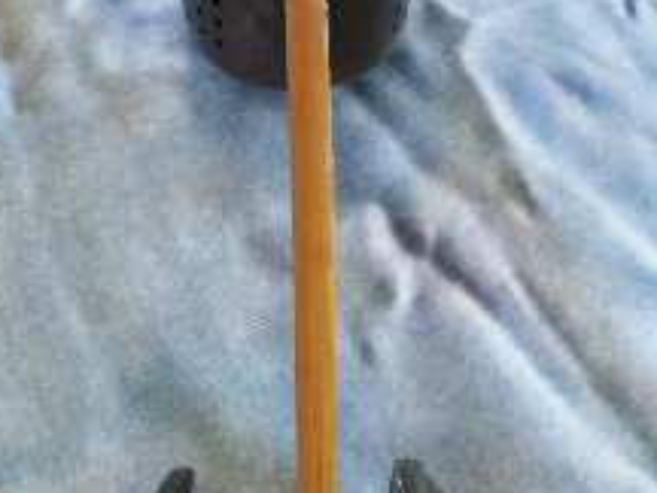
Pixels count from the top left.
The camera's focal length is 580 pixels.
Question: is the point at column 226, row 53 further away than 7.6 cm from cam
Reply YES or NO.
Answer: YES

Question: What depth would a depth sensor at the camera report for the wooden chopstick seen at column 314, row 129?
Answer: 8.5 cm

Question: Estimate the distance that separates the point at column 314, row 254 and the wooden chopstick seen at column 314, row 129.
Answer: 1.9 cm

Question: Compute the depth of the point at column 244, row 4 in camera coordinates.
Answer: 14.1 cm

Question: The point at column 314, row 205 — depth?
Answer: 8.7 cm

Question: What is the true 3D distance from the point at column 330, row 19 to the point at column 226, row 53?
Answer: 3.5 cm

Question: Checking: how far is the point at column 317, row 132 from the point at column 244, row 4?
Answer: 7.5 cm

